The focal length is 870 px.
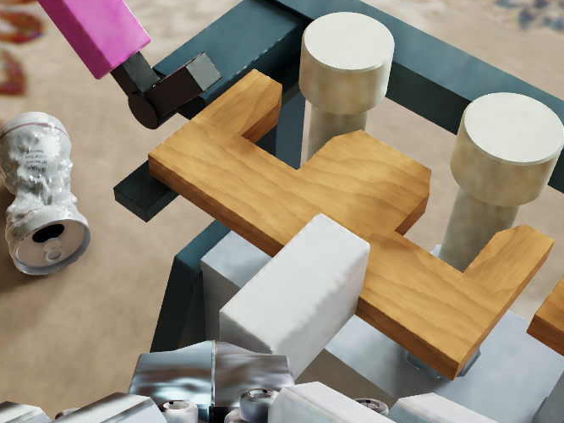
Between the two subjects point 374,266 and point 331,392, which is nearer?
point 331,392

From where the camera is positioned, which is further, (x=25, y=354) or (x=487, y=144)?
(x=25, y=354)

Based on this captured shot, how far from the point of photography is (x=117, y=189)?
0.226 m

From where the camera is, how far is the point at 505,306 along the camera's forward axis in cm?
20.0

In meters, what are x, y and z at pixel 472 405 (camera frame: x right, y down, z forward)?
(0.058, 0.060, 0.275)

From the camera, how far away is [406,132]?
687mm

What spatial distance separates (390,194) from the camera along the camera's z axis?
0.712 ft

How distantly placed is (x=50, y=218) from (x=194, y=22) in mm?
279

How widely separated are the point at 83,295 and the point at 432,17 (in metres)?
0.401

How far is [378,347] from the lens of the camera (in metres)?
0.286

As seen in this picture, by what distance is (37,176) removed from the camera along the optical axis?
1.951 feet

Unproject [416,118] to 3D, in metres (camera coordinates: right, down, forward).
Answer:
(0.106, -0.074, 0.697)

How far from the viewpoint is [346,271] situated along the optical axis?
0.594 ft

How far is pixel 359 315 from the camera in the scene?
203mm

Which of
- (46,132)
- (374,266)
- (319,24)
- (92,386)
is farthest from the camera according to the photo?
(46,132)

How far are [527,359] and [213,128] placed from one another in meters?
0.132

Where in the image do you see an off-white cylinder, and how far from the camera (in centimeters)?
(348, 88), 22.5 centimeters

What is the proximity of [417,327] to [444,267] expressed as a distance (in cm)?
1.8

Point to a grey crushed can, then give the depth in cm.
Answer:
(35, 221), 55.1 cm
